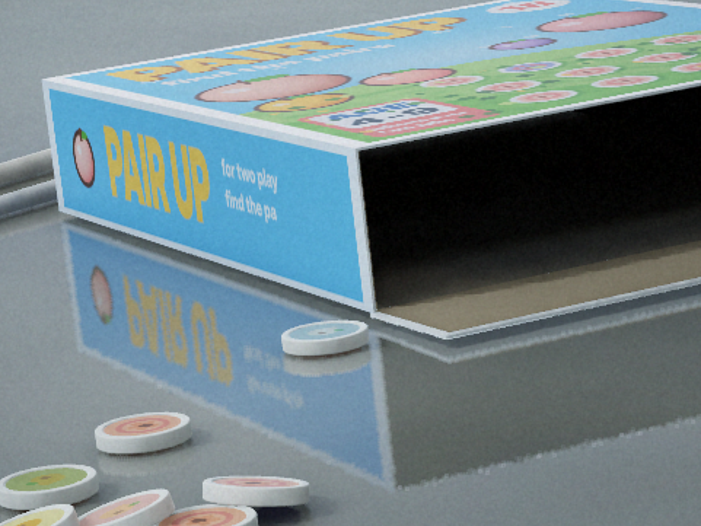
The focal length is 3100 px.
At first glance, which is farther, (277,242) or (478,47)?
(478,47)

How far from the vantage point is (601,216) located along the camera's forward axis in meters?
0.697

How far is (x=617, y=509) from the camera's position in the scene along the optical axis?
48.0cm

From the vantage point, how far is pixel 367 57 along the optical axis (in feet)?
2.472

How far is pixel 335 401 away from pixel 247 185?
11.7cm

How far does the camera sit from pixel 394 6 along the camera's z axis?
1.150 m

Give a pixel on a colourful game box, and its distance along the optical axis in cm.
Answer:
(321, 169), 63.8 cm

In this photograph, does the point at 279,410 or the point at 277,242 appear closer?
the point at 279,410

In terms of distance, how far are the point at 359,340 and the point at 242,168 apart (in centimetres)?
8.3

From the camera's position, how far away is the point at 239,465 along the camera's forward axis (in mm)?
531

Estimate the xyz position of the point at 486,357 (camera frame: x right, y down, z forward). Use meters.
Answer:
(0.026, 0.018, 0.588)

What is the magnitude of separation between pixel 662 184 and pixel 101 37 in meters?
0.468

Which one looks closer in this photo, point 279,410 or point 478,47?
point 279,410

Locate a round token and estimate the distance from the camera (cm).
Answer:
(15, 490), 51.8 cm

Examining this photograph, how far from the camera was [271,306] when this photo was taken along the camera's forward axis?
0.655m

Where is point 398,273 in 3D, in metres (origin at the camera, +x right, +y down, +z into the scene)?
(0.010, 0.002, 0.661)

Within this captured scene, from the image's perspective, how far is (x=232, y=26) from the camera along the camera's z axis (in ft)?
3.755

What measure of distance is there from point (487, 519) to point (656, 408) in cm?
6.5

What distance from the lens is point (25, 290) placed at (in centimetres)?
70.2

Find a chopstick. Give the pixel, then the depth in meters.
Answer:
[28,168], 0.854 meters
